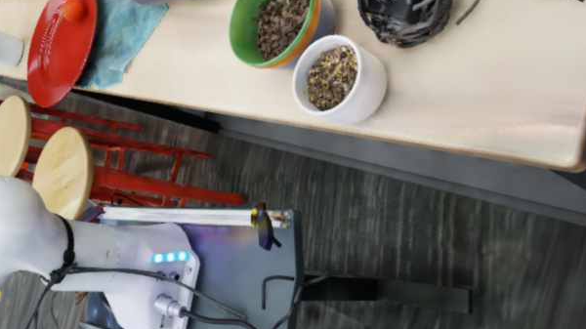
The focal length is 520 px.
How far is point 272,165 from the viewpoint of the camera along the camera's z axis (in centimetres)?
189.8

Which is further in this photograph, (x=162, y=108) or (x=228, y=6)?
(x=162, y=108)

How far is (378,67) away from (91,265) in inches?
21.01

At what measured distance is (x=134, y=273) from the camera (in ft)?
2.698

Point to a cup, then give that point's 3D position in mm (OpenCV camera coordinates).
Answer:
[7, 46], at (-630, -261, 1088)

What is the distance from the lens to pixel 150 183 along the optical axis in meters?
1.644

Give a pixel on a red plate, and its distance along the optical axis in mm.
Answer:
[48,74], 996 mm

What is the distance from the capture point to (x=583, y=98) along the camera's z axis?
0.422m

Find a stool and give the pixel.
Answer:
[62, 190]

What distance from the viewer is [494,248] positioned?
1405mm

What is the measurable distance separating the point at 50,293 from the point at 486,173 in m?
2.292

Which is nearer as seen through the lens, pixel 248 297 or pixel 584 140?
pixel 584 140

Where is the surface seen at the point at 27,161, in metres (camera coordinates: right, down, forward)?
(-1.102, -0.012, 2.067)

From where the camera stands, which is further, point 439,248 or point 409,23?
point 439,248

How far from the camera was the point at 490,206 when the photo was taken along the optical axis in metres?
1.427

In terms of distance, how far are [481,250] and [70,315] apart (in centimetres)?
202.1

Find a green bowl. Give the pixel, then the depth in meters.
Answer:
[239,19], 0.605 meters

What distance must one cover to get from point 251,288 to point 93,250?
0.256 m

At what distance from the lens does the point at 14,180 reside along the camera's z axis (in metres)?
0.666

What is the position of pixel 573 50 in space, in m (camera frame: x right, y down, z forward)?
(0.221, -0.091, 0.432)

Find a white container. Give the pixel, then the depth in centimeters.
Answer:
(349, 110), 50.6 centimeters

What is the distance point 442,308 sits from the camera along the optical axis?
1354mm
